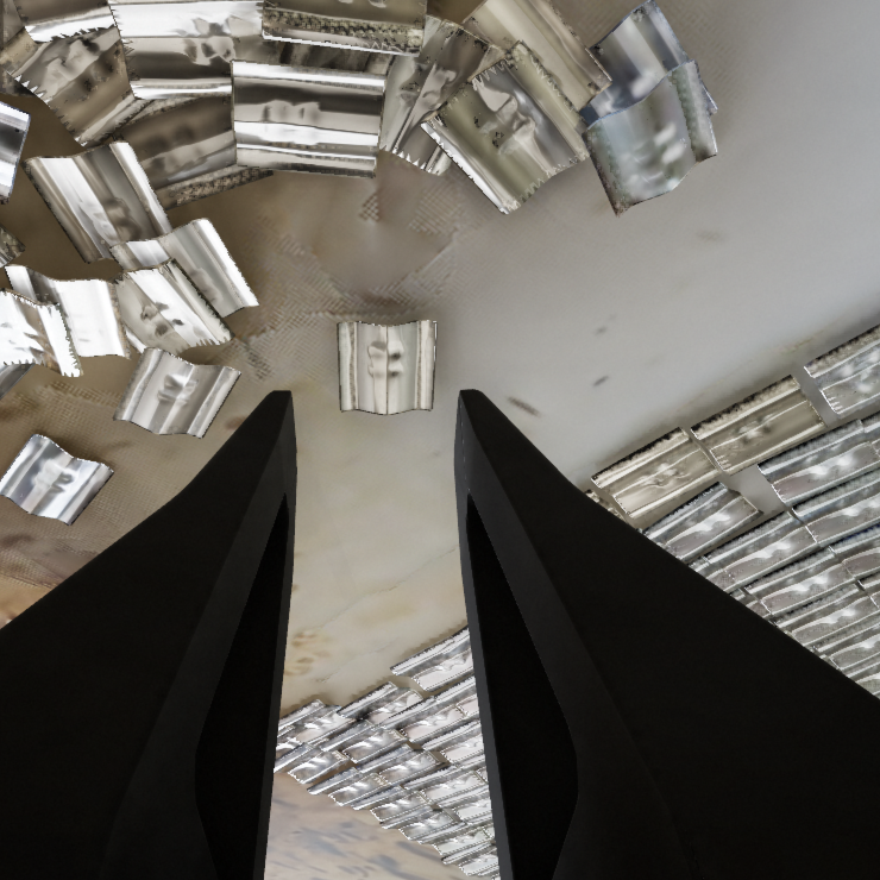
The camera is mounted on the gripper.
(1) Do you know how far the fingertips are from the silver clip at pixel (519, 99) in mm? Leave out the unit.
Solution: 49
